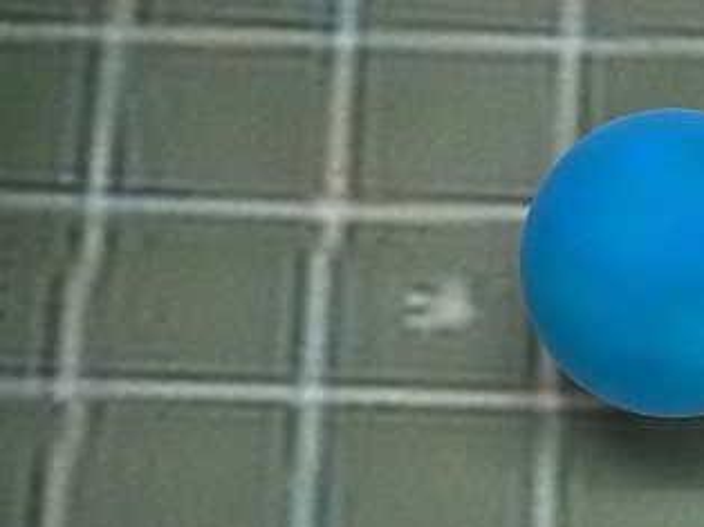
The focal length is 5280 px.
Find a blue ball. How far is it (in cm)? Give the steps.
Position in the image: (660, 232)
Edges: (673, 107), (673, 416)
Span in pixels = 416 − 107 = 309 px
Physical span ≈ 6.3 cm
Distance = focal length × physical span ÷ span in pixels = 5280 × 6.3 ÷ 309 = 107.7 cm
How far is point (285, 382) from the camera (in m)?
1.11
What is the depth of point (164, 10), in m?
1.17
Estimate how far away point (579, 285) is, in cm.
106.3
